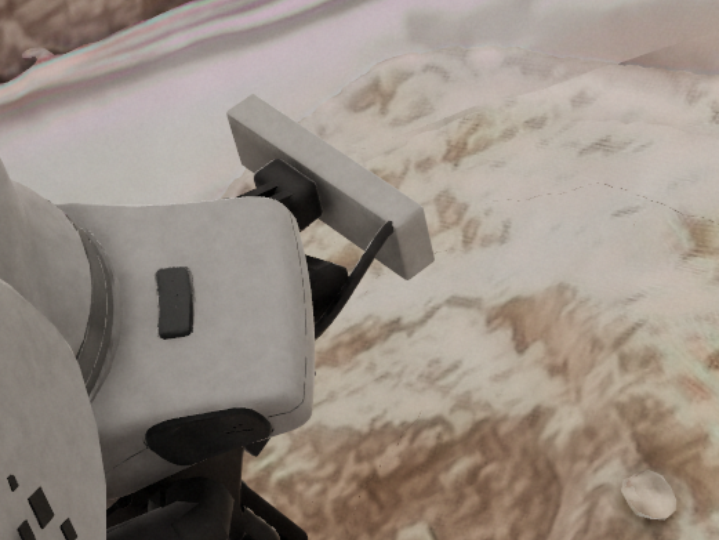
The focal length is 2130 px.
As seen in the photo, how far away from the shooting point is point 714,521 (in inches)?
29.62

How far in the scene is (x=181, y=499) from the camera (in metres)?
0.564

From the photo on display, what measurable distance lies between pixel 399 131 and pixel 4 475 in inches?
19.63

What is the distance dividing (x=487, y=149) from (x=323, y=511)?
0.189 meters

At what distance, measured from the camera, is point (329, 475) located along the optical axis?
0.813 meters

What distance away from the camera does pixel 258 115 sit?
0.657m

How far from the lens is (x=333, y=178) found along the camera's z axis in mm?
631

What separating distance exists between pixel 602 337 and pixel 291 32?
257 millimetres

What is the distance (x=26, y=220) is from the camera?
0.537 metres

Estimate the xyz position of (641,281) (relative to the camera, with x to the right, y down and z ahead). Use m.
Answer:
(0.108, 0.004, 0.815)

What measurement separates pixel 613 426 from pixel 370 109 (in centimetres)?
23.4

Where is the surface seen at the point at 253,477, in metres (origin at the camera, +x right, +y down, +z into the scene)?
(-0.041, 0.080, 0.825)

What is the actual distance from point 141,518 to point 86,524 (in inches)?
3.24

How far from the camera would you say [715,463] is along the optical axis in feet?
2.496

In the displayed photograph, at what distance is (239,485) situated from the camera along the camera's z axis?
2.061ft

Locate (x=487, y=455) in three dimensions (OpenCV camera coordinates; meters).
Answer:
(0.048, 0.069, 0.790)

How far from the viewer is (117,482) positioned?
56.5 centimetres
